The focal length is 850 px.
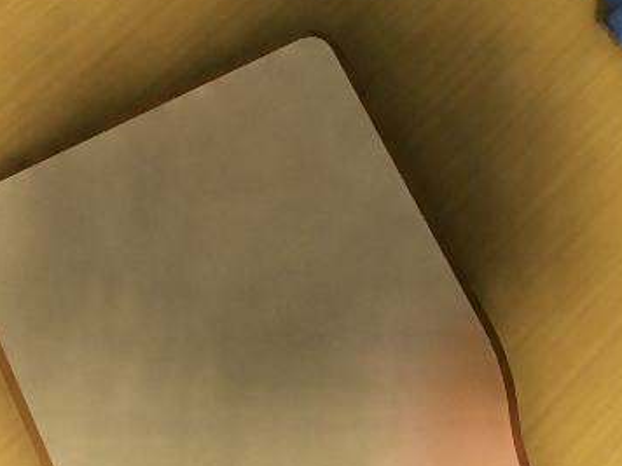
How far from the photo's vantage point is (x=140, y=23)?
0.21m

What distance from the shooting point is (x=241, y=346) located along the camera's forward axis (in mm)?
180

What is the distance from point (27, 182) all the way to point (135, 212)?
2.5 centimetres

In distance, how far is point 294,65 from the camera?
18.9cm

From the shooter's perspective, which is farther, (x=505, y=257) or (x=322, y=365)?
(x=505, y=257)

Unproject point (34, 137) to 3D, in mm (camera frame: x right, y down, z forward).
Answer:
(-67, -23, 202)

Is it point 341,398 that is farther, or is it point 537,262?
point 537,262

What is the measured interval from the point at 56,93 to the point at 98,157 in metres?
0.03

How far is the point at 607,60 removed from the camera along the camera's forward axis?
0.716 feet

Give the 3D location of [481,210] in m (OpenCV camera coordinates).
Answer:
(0.041, -0.006, 0.210)

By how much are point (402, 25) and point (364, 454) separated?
104mm

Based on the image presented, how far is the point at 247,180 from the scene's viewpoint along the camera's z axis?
0.18m

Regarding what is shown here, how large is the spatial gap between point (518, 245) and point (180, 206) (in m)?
0.08

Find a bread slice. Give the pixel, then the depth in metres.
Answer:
(214, 266), 0.182 metres

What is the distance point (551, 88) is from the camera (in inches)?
8.50

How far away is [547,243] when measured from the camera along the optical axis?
0.691ft

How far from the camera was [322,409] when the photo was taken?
180mm
